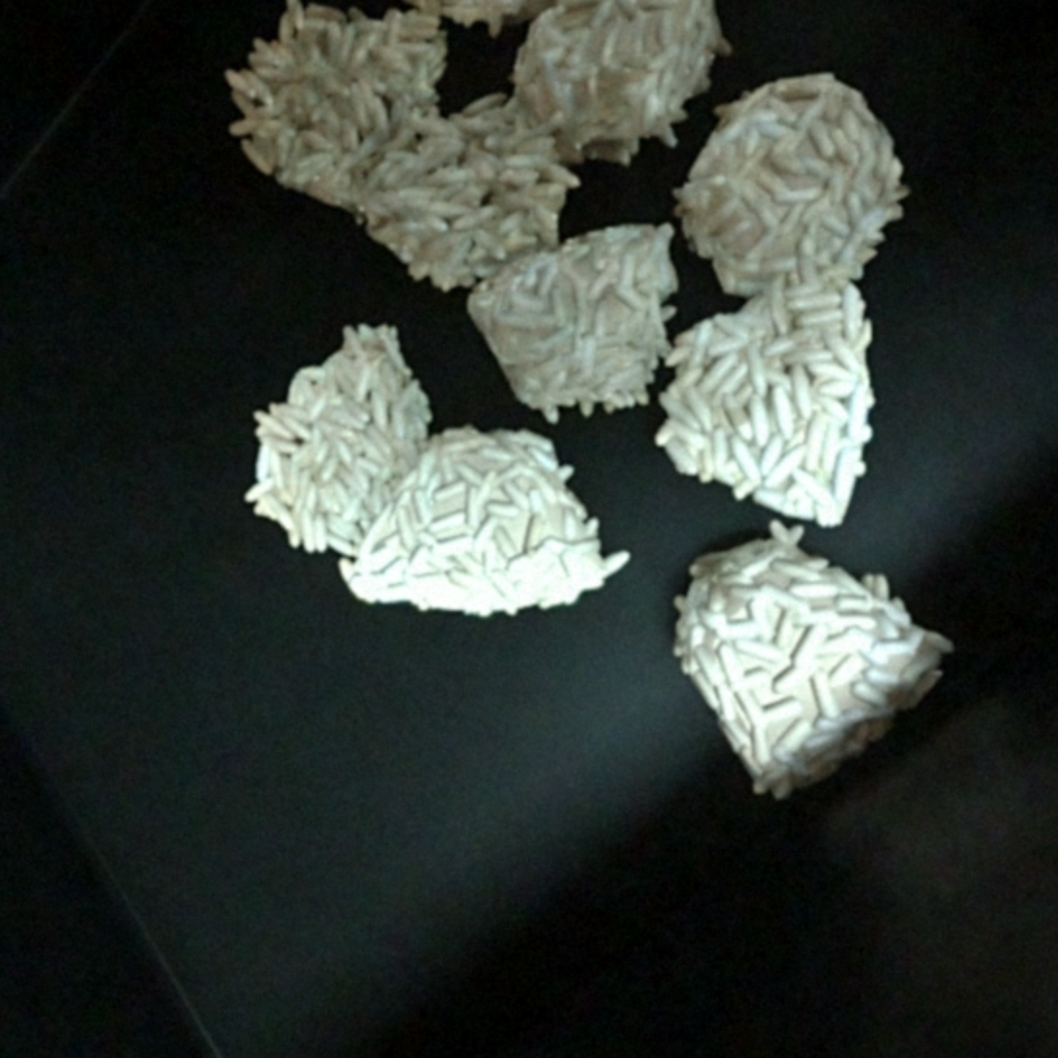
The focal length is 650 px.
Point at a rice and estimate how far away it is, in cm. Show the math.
Location: (492, 217)
Edges: (414, 280), (527, 110)
Apparent span = √((527 − 414)² + (280 − 110)²) = 204 px
Actual span ≈ 2.8 cm
Distance = focal length × actual span / apparent span = 650 × 2.8 / 204 = 8.9 cm
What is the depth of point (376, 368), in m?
0.09
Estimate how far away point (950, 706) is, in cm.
7.2
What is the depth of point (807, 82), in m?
0.08
